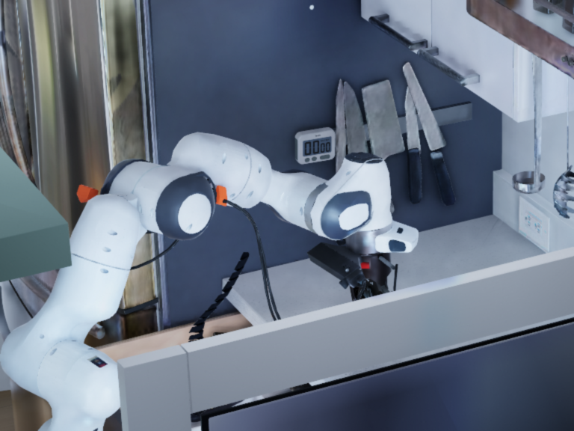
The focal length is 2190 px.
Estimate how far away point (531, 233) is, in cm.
450.2
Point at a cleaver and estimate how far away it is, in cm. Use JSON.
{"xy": [386, 144], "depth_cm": 445.1}
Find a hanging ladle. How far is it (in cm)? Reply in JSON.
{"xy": [534, 178], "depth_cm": 376.7}
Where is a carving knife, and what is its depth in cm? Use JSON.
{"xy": [412, 156], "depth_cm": 448.2}
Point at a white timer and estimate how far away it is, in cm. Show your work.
Position in the image: (312, 151)
Edges: (295, 148), (334, 142)
Span in the image = √((334 − 295)² + (148 − 142)²) = 39 px
Actual span ≈ 8.3 cm
Depth = focal length × actual span / span in the image = 2190 × 8.3 / 39 = 466.1 cm
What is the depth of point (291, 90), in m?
4.331
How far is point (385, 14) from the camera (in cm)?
420.8
